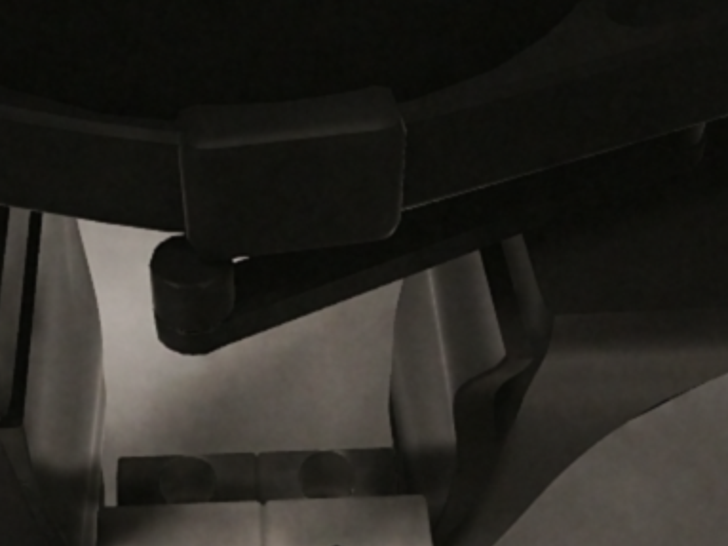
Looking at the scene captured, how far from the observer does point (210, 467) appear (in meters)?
0.165

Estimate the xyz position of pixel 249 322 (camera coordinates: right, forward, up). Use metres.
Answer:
(-0.008, 0.093, -0.003)

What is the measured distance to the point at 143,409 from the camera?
22.7 cm

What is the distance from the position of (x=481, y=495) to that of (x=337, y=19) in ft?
0.220

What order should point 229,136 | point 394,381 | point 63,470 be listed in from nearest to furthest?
point 229,136 < point 63,470 < point 394,381

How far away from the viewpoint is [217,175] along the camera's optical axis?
83 millimetres

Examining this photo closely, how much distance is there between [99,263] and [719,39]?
0.561 feet

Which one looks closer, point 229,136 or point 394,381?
point 229,136

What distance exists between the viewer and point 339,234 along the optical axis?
0.292ft

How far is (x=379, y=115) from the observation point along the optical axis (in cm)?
8.4

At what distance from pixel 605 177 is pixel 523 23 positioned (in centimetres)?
1.8

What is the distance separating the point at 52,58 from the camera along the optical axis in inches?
3.30

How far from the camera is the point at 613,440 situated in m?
0.228

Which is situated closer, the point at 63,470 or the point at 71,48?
the point at 71,48

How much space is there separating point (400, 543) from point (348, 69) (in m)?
0.067

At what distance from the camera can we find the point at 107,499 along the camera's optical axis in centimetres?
21.5

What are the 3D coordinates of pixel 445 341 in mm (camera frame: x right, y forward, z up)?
(7, 125, -6)

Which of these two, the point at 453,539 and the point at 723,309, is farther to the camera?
the point at 453,539

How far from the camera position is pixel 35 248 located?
119mm

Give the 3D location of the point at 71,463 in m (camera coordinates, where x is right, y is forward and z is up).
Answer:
(-0.029, 0.132, -0.019)

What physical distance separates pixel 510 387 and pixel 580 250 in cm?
1.9

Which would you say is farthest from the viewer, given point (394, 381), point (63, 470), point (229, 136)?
point (394, 381)

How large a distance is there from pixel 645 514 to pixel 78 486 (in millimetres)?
113
